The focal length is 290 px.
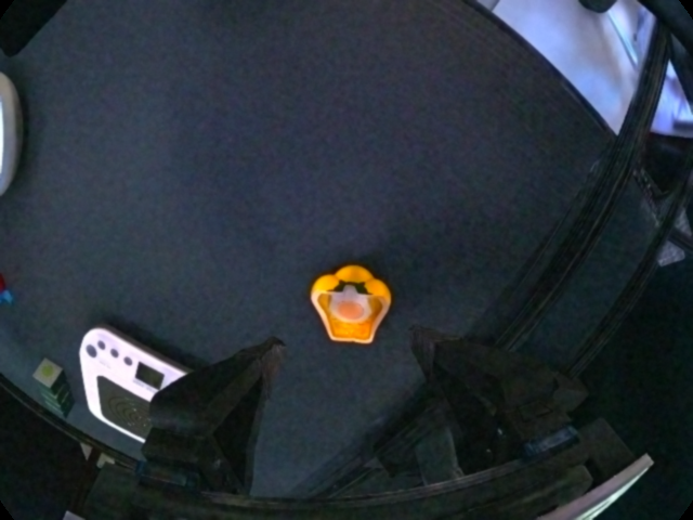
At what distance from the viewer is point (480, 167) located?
0.168 metres

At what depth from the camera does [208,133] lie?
14.6cm

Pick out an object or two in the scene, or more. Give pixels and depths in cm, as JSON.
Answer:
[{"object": "dark green block", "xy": [47, 368], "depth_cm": 21.6}]

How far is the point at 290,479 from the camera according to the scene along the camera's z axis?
0.364 metres

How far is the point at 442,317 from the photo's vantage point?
0.729ft

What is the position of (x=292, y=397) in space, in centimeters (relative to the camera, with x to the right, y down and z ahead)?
(-5.2, 13.2, 25.6)

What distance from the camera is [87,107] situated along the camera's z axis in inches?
4.82

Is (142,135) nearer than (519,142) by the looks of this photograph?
Yes

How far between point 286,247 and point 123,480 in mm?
156

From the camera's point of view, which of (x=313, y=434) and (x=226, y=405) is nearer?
(x=226, y=405)

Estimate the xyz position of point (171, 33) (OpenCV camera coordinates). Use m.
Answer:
(-0.104, -0.135, 0.113)

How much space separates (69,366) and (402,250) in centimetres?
41.8

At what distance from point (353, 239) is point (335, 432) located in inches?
9.33

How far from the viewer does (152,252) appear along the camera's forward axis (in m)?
0.177

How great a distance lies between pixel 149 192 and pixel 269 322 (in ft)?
0.418

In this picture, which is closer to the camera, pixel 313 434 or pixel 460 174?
pixel 460 174

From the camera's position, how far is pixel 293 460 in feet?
1.077

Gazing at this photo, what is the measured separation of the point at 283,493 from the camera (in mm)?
401
